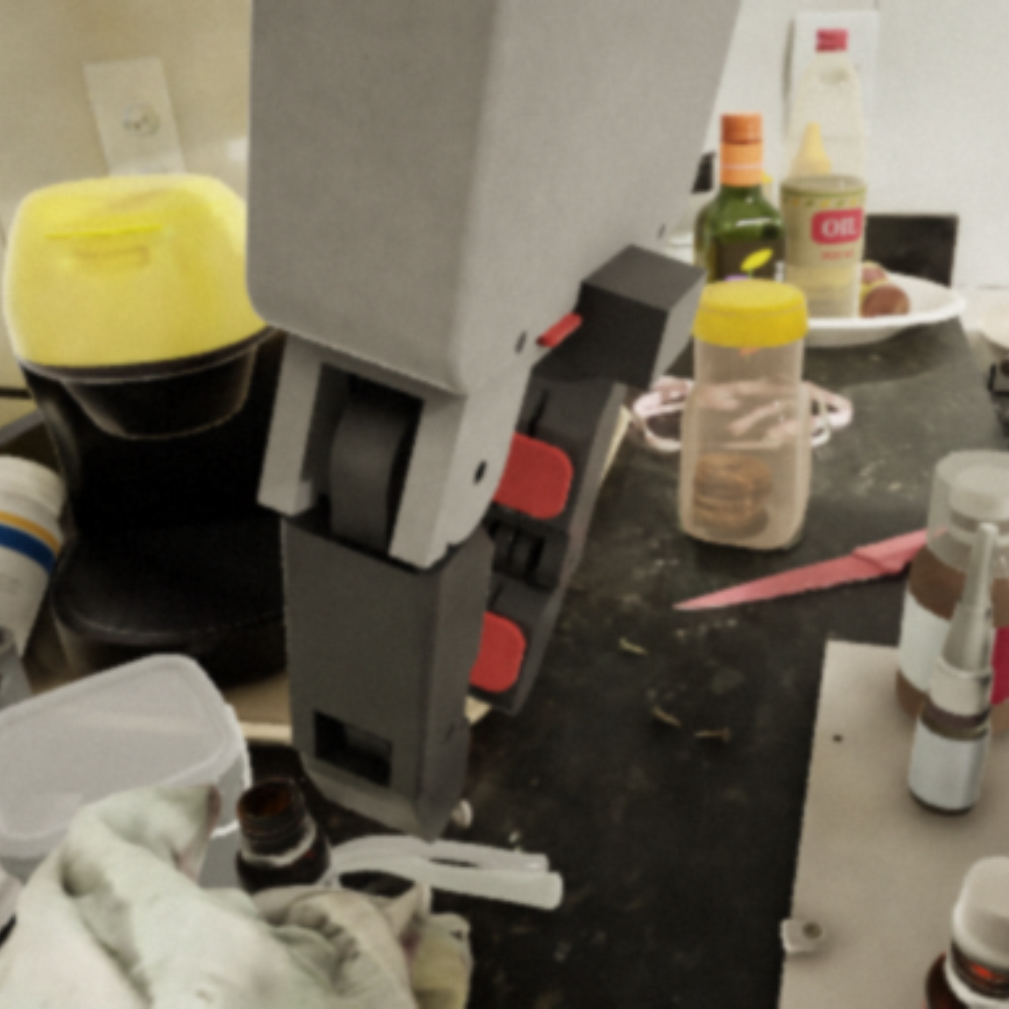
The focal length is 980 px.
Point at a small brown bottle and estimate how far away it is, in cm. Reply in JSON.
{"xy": [264, 807], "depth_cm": 33.9}
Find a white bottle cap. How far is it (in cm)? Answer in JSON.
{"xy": [1005, 897], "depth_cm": 24.9}
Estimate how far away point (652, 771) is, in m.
0.44
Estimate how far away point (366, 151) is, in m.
0.17
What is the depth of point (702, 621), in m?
0.54
